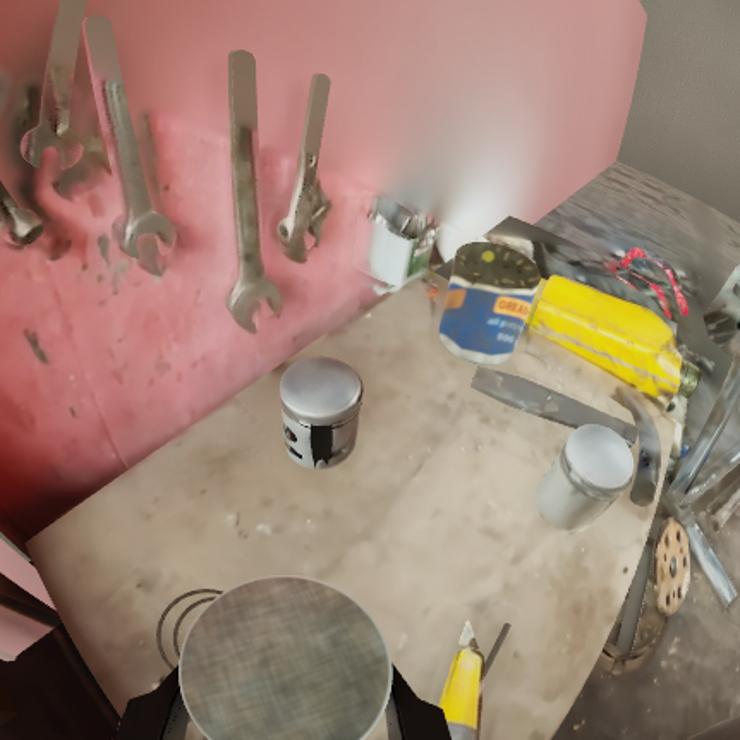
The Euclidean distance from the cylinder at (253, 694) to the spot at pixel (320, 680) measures 0.017 meters.
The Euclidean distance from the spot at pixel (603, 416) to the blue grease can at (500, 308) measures 0.139 meters.
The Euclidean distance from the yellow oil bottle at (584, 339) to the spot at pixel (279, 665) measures 0.440 meters.
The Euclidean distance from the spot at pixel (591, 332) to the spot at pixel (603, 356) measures 0.035 meters.
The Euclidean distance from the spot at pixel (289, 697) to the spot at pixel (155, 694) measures 0.036 meters.
